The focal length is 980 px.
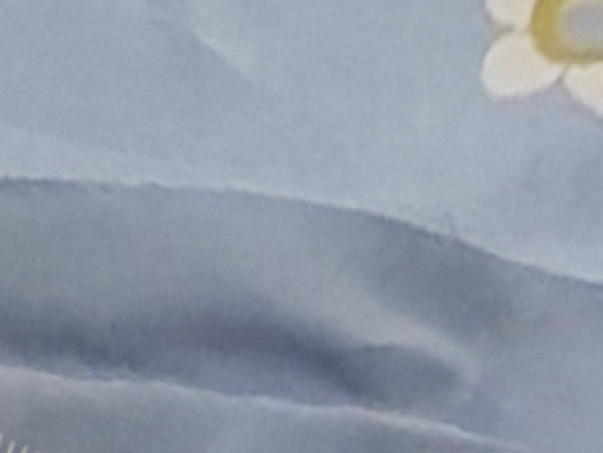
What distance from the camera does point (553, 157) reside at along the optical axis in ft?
0.704

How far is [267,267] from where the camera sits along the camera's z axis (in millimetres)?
229

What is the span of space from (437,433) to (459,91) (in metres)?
0.079

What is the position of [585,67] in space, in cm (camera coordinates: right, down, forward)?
(6.3, -3.5, 21.2)

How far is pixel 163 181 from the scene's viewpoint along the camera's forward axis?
0.754ft

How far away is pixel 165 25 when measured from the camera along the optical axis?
0.227m

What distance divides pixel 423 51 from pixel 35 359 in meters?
0.118

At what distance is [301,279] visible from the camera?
0.228 m

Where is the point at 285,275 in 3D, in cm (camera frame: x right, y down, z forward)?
(-0.4, 1.1, 22.8)

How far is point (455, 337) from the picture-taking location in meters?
0.224

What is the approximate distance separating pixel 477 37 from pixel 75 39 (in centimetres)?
9.2

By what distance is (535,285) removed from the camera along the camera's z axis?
21.9 centimetres

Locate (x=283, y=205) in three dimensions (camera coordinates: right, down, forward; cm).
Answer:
(-0.4, -0.5, 22.6)

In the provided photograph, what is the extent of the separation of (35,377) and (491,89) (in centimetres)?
12.8

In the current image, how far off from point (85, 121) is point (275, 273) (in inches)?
2.20

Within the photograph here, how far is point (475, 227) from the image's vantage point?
22.0 centimetres

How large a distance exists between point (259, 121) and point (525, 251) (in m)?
0.067

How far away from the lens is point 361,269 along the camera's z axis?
0.225 m
